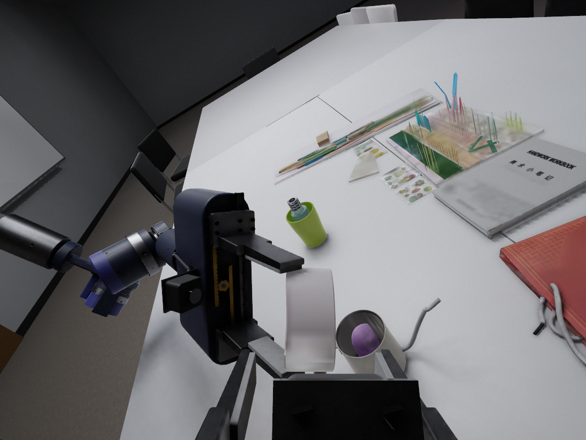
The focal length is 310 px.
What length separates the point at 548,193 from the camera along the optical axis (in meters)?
0.530

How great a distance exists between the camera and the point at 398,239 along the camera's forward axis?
0.637 m

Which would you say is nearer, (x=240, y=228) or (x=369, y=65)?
(x=240, y=228)

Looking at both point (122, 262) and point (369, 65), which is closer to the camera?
point (122, 262)

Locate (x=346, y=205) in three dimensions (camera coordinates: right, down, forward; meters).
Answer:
(0.138, -0.036, 0.809)

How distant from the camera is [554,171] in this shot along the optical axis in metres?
0.557

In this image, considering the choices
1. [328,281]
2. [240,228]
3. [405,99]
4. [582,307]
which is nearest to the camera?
[328,281]

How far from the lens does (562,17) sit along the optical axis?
101.0 centimetres

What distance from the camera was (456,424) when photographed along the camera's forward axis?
0.374m

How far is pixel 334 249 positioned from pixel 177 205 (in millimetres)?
452

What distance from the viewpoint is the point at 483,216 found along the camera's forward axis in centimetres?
55.5

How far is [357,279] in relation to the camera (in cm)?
61.2

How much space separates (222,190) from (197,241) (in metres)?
1.054

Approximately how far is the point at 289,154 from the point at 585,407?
3.532 ft

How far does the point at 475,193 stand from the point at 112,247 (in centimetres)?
63.0

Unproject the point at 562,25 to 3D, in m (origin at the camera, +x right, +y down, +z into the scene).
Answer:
(0.850, -0.612, 0.972)

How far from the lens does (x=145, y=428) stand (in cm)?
59.1

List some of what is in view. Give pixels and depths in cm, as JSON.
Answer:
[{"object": "green cup", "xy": [312, 234], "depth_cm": 71.9}, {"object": "white tape roll", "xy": [318, 323], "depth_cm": 17.7}, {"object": "grey book", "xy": [483, 199], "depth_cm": 58.6}, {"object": "long multicoloured strip", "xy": [350, 133], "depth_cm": 108.1}]
